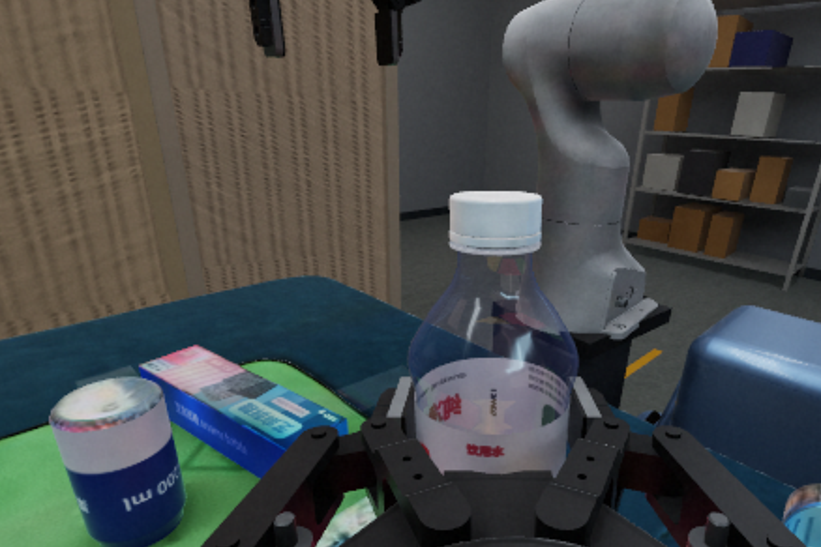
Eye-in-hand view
Prompt: If we only count the gripper's forward direction, how far is the round can at column 105, row 429 from the fingertips? Report lengths in metres. Tell me briefly.
Response: I'd say 0.06 m.

Prompt: Across and up/down, how far is the round can at column 105, row 429 from where the TCP is pointing? Report lengths in metres. Tell me briefly.
Response: Jog 0.21 m to the left and 0.05 m down.

